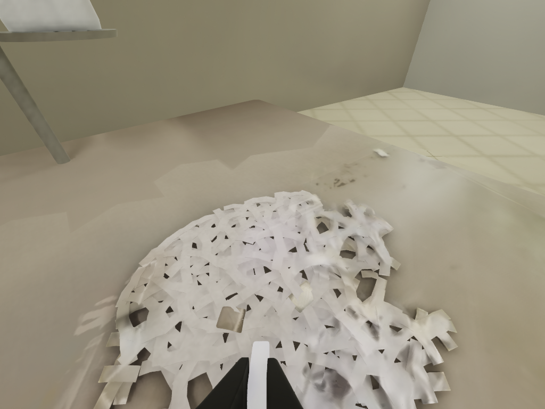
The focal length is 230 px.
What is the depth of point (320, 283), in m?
0.130
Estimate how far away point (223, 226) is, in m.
0.167
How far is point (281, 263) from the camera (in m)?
0.139
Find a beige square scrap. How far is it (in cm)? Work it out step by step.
Pixel: (226, 321)
Endpoints: (219, 315), (243, 321)
Span in the image = √((243 - 219)² + (321 - 315)²) = 25 px
True span ≈ 1.3 cm
Depth = focal length · true span / span in the image = 230 · 1.3 / 25 = 12.0 cm
